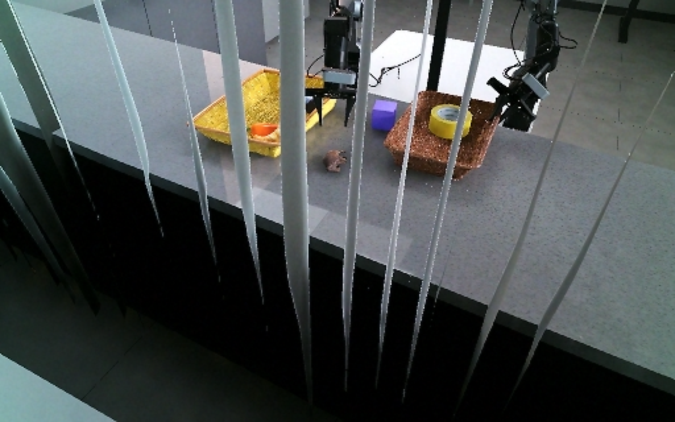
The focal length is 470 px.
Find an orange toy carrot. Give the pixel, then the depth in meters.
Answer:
[263,128], 1.235 meters

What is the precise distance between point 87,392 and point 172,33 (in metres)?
1.884

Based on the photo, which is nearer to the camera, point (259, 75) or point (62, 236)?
point (259, 75)

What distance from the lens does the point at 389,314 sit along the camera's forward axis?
1.082 metres

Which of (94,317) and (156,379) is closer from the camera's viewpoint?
(156,379)

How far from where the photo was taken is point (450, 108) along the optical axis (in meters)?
1.303

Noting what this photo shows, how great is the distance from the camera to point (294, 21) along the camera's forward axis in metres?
0.660

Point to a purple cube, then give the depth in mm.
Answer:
[379,121], 1307 mm

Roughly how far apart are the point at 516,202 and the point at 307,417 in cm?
98.4

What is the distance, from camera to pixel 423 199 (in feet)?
3.560

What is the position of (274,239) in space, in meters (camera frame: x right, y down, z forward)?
(-0.150, 0.068, 1.126)

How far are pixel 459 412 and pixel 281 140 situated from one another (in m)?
0.853

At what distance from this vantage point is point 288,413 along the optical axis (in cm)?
155.9

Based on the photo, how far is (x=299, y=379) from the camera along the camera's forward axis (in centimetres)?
149.6

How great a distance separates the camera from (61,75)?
1.548 m

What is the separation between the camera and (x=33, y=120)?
1326mm

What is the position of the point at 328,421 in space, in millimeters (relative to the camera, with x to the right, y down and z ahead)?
(-28, 690, 1542)

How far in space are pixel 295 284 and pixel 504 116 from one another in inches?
28.06

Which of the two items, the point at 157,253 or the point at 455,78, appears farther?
the point at 455,78
